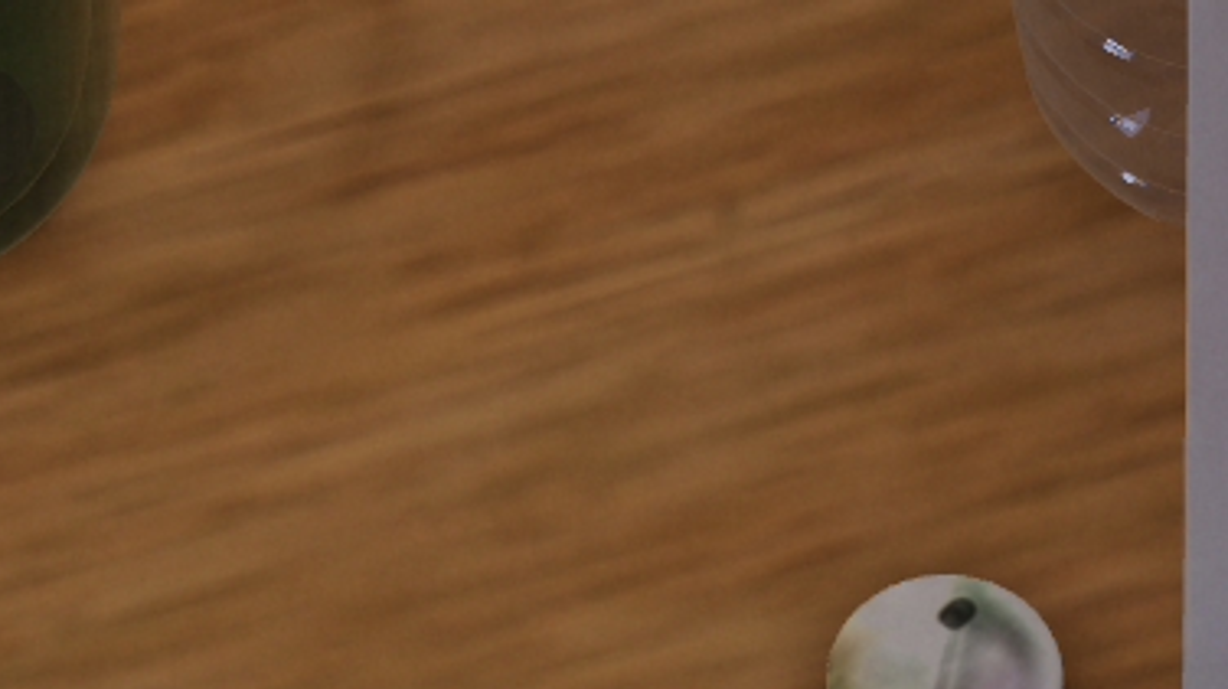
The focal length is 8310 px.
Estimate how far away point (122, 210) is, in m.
1.033
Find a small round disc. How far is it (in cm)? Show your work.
Pixel: (899, 671)
Endpoints: (827, 682), (1063, 682)
Span in the image = 1063 - 827 = 236 px
Real span: about 2.8 cm
Distance from the camera = focal length * real span / span in the image = 8310 * 2.8 / 236 = 98.6 cm
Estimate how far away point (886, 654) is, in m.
0.986
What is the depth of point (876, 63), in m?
1.034
